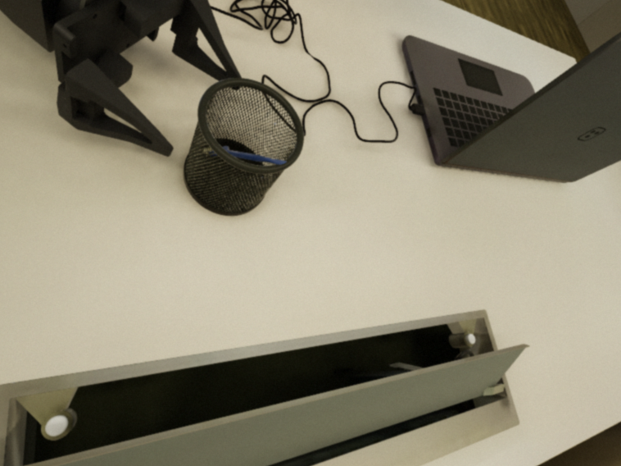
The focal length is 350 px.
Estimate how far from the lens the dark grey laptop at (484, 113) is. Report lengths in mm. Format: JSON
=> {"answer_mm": 608}
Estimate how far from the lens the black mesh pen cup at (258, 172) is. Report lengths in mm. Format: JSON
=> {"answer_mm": 271}
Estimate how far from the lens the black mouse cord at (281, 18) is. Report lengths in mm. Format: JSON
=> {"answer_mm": 452}
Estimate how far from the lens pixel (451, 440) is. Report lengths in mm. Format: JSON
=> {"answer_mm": 375}
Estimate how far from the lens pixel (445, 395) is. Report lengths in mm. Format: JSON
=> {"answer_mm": 373}
